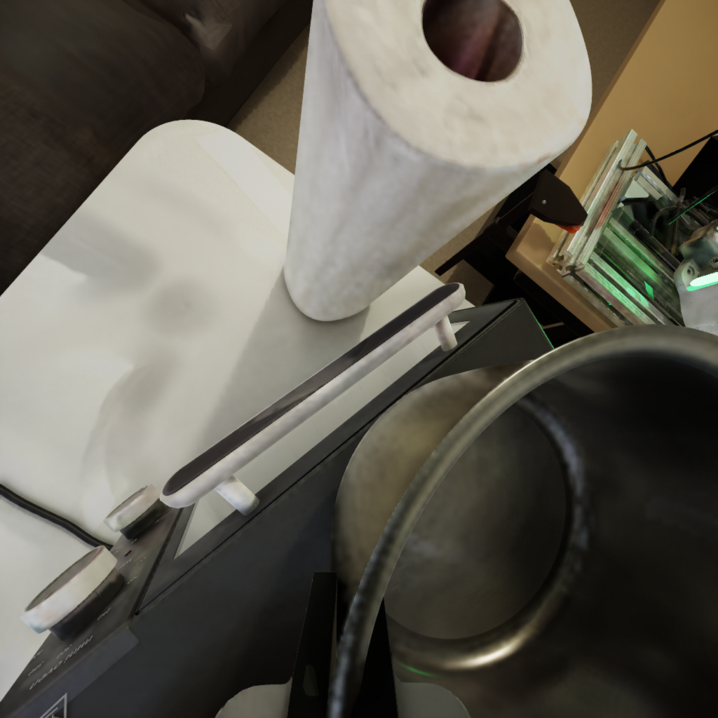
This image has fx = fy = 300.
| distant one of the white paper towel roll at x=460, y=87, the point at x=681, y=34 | The point at x=681, y=34 |
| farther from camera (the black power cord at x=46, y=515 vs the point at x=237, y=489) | The black power cord at x=46, y=515 |
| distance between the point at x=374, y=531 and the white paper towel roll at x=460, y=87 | 0.148 metres |
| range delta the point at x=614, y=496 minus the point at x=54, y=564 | -0.149 metres |
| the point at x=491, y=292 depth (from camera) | 1.179 metres |
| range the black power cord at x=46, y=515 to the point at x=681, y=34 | 1.279 metres |
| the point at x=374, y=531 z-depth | 0.067 metres |
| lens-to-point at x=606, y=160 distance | 0.501 metres |
